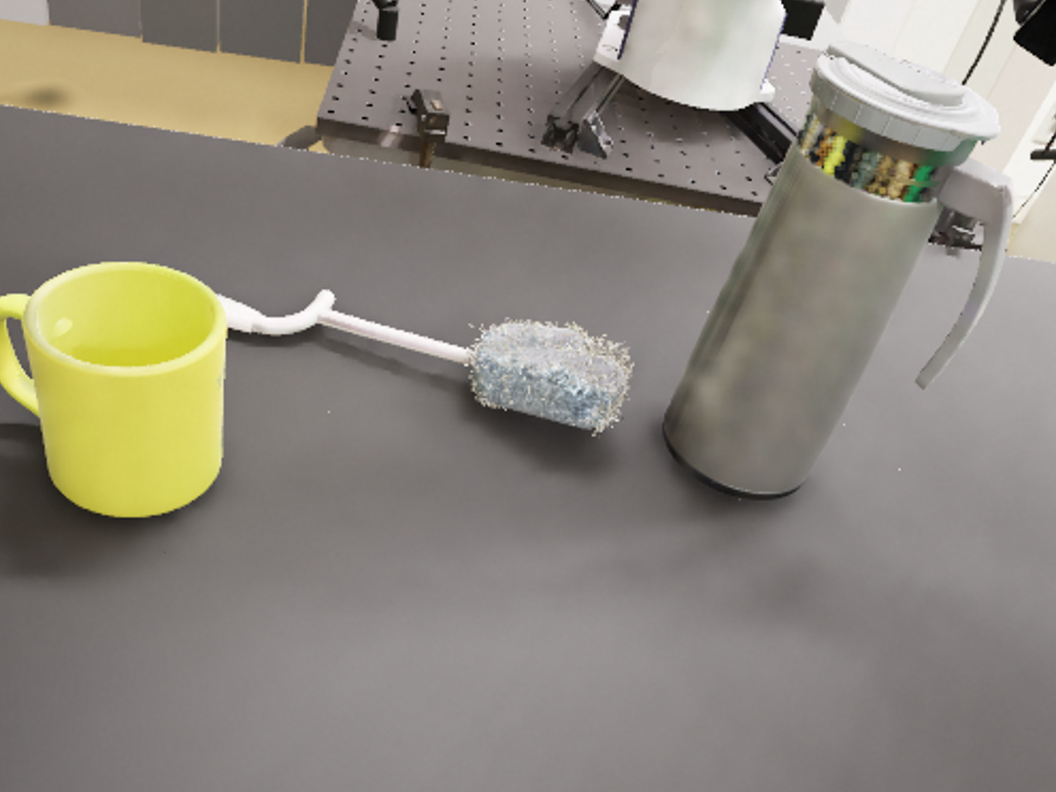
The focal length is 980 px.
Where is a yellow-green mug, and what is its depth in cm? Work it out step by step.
Location: (162, 377)
Opposite edges: (80, 268), (175, 508)
Apparent size = sqrt((175 - 80)**2 + (508 - 268)**2) = 258 px
Actual size ~ 12.3 cm
Depth = focal length * actual size / apparent size = 980 * 12.3 / 258 = 46.7 cm
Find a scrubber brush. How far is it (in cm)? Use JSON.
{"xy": [535, 369], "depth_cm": 55.4}
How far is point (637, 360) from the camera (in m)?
0.666
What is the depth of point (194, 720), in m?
0.409
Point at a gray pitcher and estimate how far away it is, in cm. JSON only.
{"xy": [831, 239], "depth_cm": 47.5}
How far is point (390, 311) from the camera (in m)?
0.652
